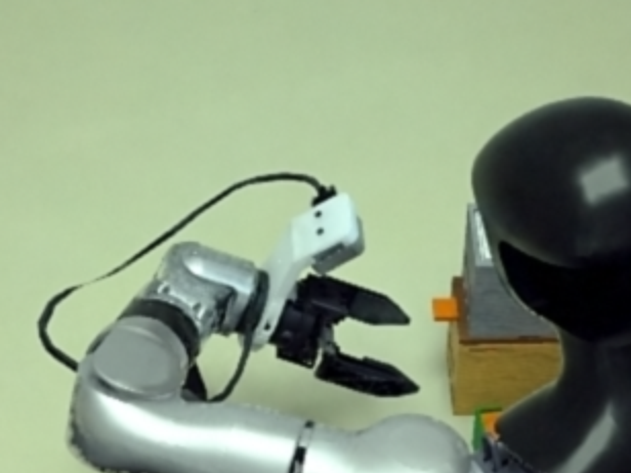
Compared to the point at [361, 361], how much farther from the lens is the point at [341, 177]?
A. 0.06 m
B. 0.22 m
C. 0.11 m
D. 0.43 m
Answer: D
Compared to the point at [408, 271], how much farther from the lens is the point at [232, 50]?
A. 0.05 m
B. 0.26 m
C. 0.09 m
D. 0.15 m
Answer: B
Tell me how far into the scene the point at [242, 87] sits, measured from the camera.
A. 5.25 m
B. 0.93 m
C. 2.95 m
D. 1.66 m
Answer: D
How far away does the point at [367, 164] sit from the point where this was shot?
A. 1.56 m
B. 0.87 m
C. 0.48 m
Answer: A
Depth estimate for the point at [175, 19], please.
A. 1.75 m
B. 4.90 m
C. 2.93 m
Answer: A
